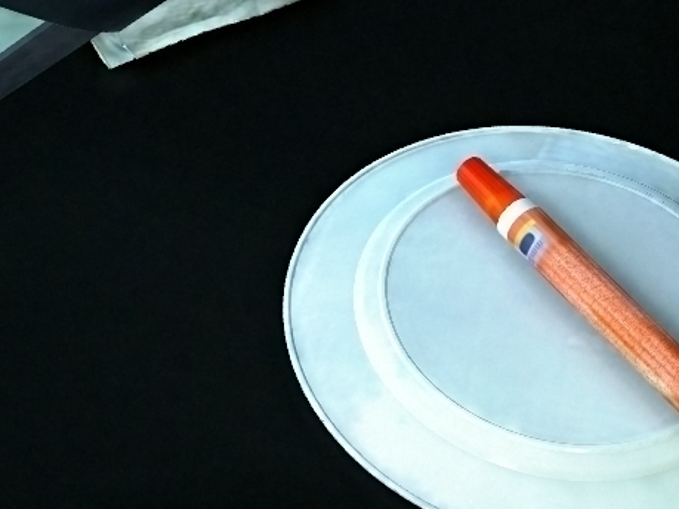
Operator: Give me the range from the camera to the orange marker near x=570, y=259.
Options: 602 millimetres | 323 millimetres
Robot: 602 millimetres
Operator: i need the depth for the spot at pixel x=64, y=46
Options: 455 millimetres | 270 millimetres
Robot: 270 millimetres
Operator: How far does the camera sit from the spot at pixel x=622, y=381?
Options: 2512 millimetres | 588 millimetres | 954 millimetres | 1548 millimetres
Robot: 588 millimetres
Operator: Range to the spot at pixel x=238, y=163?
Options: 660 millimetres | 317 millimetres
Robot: 660 millimetres
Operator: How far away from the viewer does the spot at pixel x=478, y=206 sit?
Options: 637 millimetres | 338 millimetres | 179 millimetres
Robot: 637 millimetres
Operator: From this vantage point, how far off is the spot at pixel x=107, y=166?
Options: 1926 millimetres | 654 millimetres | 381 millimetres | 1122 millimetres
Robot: 654 millimetres
